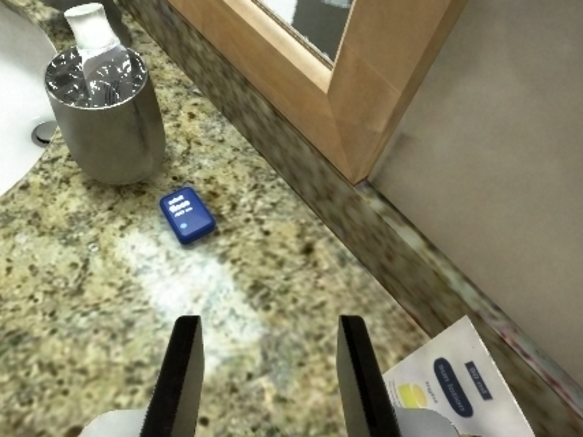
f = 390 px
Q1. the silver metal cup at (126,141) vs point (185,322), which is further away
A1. Looks like the silver metal cup at (126,141).

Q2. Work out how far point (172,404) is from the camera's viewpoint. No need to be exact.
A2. Approximately 3 inches.

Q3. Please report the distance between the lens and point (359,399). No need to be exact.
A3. Roughly 3 inches from the viewpoint.

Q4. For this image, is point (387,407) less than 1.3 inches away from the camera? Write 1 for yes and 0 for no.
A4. 0

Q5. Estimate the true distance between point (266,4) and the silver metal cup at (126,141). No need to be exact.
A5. Approximately 6 inches.

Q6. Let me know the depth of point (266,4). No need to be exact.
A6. Close to 12 inches.

